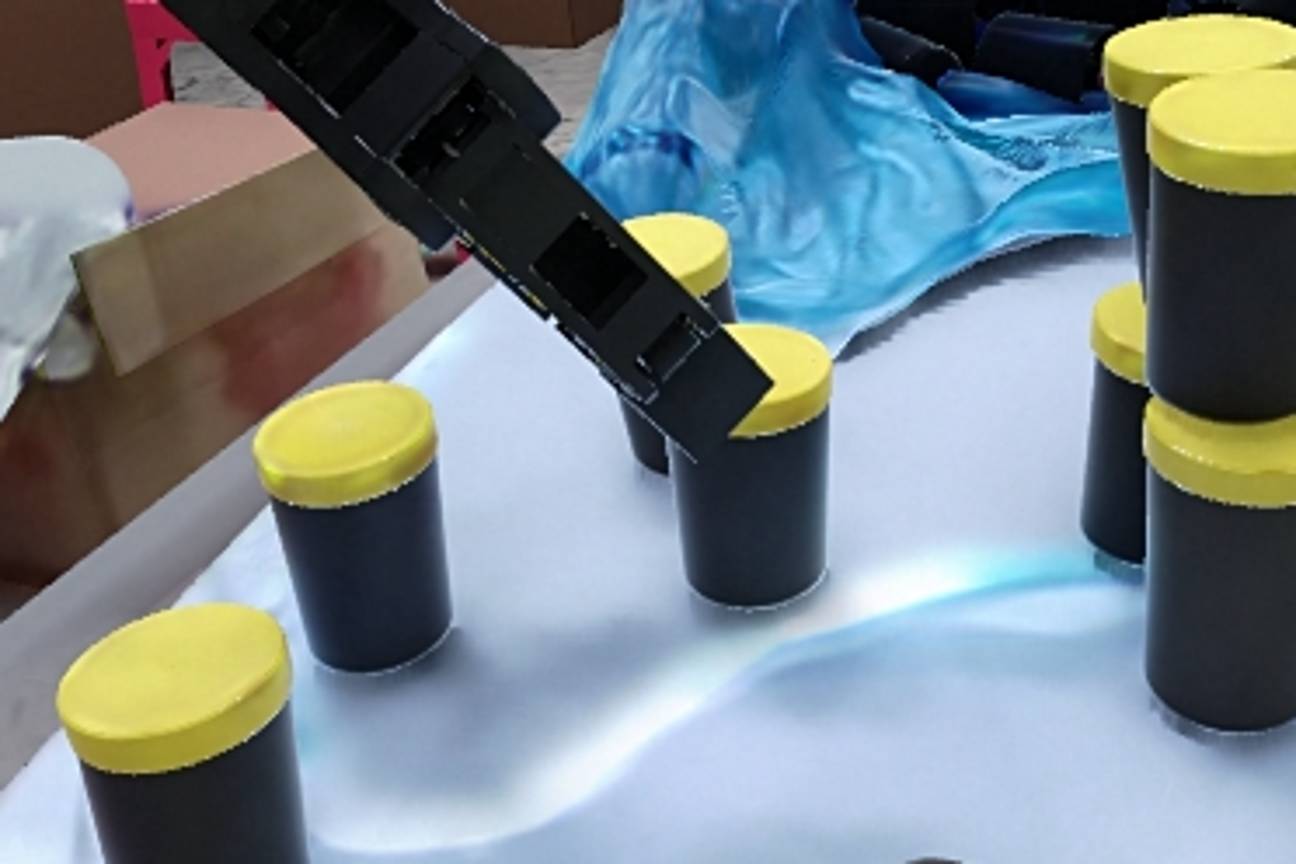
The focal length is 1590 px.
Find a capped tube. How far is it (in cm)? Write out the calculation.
Location: (1217, 534)
Edge pixels: (1250, 425), (1250, 735)
Size in pixels = 735 - 425 = 310 px
Real size ≈ 5.2 cm
Depth = focal length · real size / size in pixels = 1590 · 5.2 / 310 = 26.7 cm
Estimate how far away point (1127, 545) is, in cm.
30.0
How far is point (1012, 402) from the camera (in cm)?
36.5
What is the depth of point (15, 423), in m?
1.53
